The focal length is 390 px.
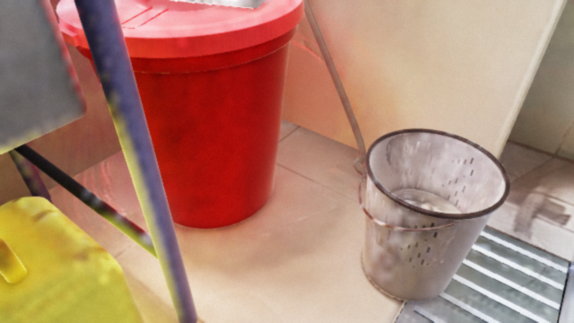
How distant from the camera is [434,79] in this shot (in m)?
1.020

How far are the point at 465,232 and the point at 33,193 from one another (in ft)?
3.381

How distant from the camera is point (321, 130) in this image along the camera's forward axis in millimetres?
1359

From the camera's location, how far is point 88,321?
54.7 centimetres

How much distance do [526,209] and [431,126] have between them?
13.69 inches

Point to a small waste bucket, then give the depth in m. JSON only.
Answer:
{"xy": [462, 176], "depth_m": 0.853}

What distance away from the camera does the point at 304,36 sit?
3.943 feet

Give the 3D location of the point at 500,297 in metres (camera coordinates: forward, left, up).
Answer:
(0.869, -0.477, -0.303)

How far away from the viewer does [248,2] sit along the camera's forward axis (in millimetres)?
777

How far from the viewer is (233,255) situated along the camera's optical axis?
0.959 meters

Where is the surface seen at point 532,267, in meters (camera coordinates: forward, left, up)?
(0.930, -0.586, -0.254)

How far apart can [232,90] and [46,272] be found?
0.428 m

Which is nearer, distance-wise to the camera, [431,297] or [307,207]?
[431,297]

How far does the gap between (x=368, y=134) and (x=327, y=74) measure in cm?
22.9

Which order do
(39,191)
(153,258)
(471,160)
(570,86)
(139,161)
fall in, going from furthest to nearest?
1. (570,86)
2. (39,191)
3. (153,258)
4. (471,160)
5. (139,161)

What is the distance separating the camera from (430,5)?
93.5 centimetres

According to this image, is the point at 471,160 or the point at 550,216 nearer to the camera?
the point at 471,160

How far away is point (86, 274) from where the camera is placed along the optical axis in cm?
53.6
